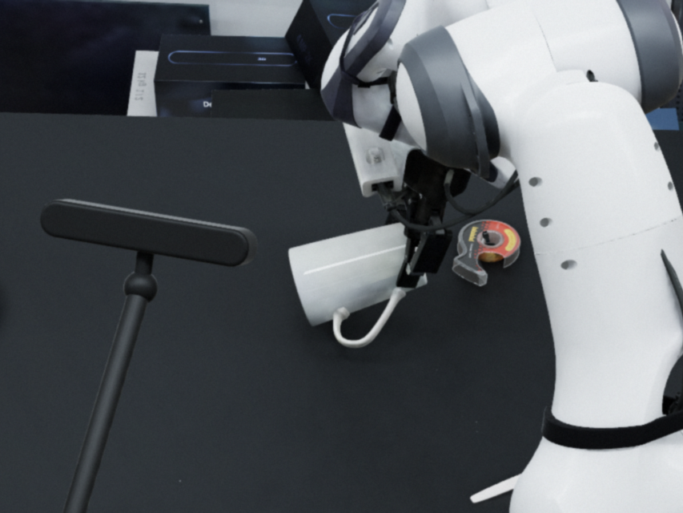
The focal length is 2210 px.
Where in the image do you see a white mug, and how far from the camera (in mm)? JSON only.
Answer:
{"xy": [330, 288], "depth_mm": 2270}

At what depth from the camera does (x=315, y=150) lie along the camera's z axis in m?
2.56

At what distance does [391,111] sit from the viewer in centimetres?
201.9

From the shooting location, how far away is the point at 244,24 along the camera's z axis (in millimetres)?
3039

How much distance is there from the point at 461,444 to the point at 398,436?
64mm

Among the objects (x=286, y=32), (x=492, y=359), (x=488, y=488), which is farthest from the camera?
(x=286, y=32)

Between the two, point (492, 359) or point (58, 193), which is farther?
point (58, 193)

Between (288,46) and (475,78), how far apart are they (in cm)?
133.3

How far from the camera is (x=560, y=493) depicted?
1547mm

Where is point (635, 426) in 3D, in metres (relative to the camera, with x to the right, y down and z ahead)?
(0.205, 0.119, 1.544)

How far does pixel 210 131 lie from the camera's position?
2.59 metres

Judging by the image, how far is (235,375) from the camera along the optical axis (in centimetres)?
229.2

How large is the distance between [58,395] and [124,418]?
7.7 centimetres

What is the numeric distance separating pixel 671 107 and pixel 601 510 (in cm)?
159.5

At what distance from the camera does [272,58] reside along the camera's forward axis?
9.534 feet

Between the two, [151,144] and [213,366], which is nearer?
[213,366]

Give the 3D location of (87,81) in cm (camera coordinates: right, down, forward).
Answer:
(-35.5, -24.4, 309.2)

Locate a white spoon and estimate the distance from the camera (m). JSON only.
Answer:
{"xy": [504, 488], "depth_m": 2.166}

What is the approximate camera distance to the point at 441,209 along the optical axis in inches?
87.01
